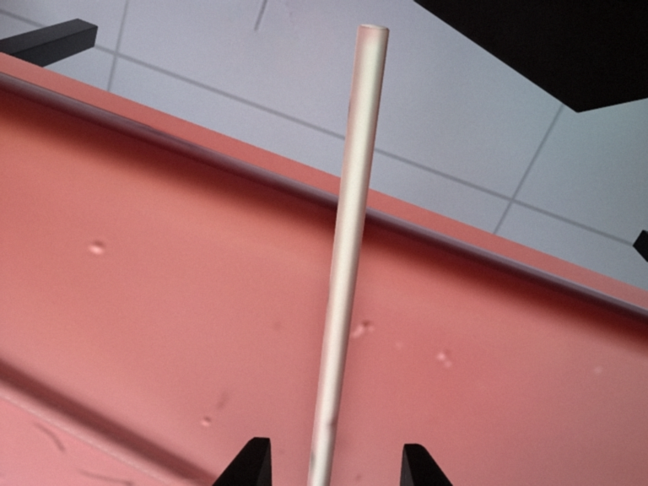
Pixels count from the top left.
**How long would a straight line from the spot at pixel (375, 29) to the spot at pixel (631, 82) be, in m? No need to be exact.**
0.60 m

**Along the viewing direction, how far away is the long white stick at pixel (362, 121), in m? No need to be exact.**
0.12 m

**Report the depth value at the spot at pixel (631, 82). Answer in m. No need to be exact.**
0.63 m

**From the camera, how far is the spot at pixel (375, 29), in m? No need to be exact.**
0.11 m

**Looking at this photo, what's the depth of the spot at pixel (339, 281), in m? No need to be exact.**
0.14 m

